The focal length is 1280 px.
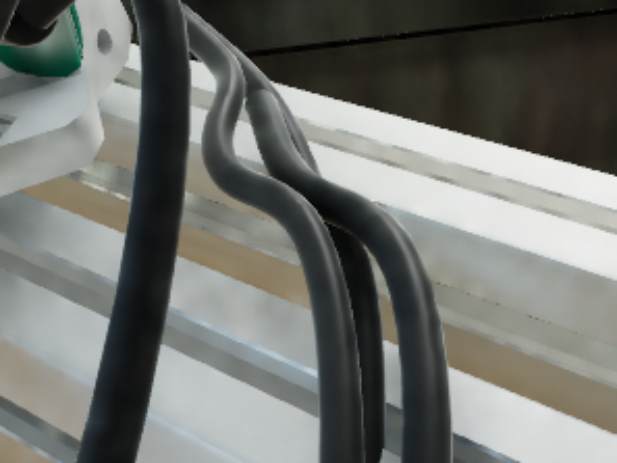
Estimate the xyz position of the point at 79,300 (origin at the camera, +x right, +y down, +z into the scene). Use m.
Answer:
(-0.045, 0.013, 0.260)

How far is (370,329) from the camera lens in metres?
0.21

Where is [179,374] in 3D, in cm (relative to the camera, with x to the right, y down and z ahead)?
(-2.1, 2.3, 21.6)

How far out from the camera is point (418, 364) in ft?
0.62

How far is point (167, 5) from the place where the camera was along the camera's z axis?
0.16m

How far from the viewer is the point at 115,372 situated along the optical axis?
0.446 feet

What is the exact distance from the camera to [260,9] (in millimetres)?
687

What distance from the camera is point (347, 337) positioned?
0.20m

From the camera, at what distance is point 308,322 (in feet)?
0.74

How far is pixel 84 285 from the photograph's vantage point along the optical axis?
252mm

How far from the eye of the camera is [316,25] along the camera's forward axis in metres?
0.69
